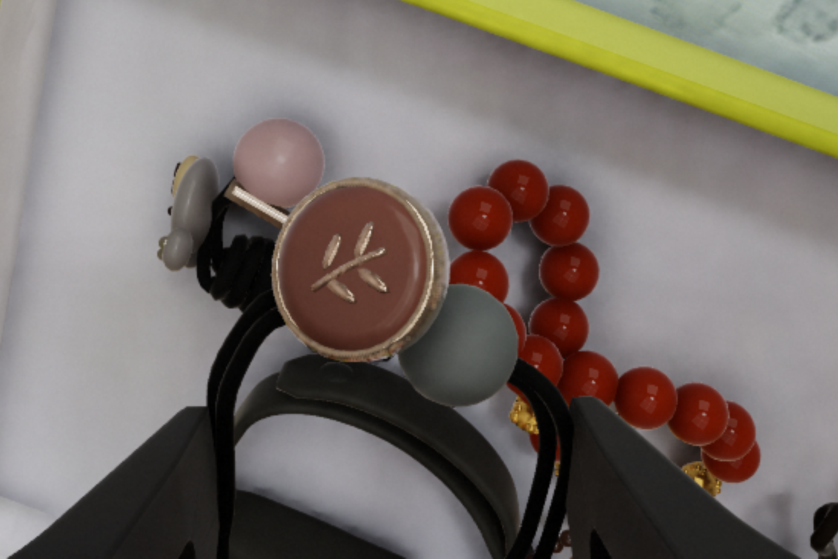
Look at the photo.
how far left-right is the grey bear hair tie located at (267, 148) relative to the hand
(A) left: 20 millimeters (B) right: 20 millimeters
(A)
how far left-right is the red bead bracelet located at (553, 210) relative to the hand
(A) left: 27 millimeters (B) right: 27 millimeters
(B)
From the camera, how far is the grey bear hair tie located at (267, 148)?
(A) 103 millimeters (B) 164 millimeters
(B)
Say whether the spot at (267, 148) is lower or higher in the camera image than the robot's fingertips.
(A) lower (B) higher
(B)
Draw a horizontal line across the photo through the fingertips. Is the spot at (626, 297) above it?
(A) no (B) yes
(B)
